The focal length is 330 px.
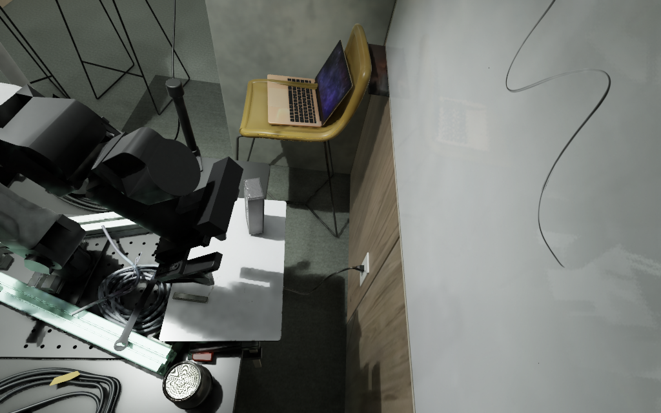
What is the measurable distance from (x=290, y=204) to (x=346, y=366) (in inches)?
36.31

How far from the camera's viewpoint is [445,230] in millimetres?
583

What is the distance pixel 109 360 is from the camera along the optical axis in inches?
22.12

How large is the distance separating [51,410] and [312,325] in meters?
1.134

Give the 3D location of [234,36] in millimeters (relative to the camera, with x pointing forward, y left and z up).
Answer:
(1416, 416, 738)

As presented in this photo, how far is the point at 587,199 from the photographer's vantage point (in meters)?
0.293

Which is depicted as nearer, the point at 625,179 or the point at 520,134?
the point at 625,179

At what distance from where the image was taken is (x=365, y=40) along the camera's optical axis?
118.2 centimetres

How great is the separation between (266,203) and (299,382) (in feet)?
3.406

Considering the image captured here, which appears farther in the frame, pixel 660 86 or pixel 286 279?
pixel 286 279

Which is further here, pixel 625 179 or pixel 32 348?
pixel 32 348

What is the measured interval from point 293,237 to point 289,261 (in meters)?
0.146

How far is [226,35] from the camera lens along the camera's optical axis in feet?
4.643

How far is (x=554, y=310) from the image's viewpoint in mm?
316

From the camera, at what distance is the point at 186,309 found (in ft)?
1.871

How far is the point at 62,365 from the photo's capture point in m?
0.549

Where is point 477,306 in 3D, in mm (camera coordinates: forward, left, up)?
(451, -204, -138)
